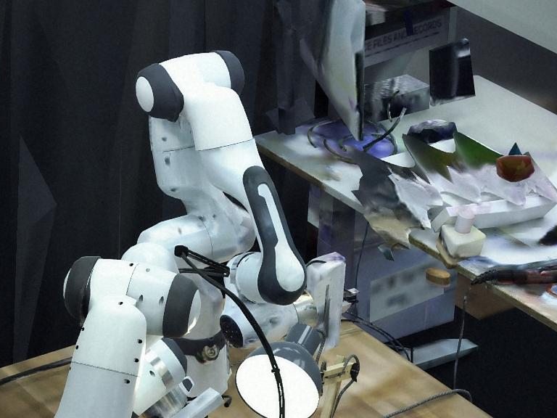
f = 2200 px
(1) Please verify whether the lens is less than 2 metres from the off-white container at (x=463, y=245). Return a boolean.
Solution: false
(2) farther from camera: the crumpled wrapping at (x=403, y=192) than the point at (x=74, y=395)? Return a boolean.
Solution: true
(3) Tell me how far into the scene the point at (x=137, y=189) sits, measured from the camera. Give it in meters. Tell me briefly.
Solution: The depth of the point at (x=137, y=189) is 5.51 metres.
(4) Is the separation between the point at (x=120, y=298) and the camera under 5.5 metres? Return a boolean.
Solution: true
(5) From this vantage point, how far off is the point at (x=502, y=233), in meters? Answer in a sentence.
Solution: The point at (x=502, y=233) appears at a camera distance of 4.98 metres.
(6) Out of the point at (x=143, y=261) and the point at (x=159, y=2), which is closer in? Answer in a sentence.
Solution: Comparing the point at (x=143, y=261) with the point at (x=159, y=2), the nearer to the camera is the point at (x=143, y=261).
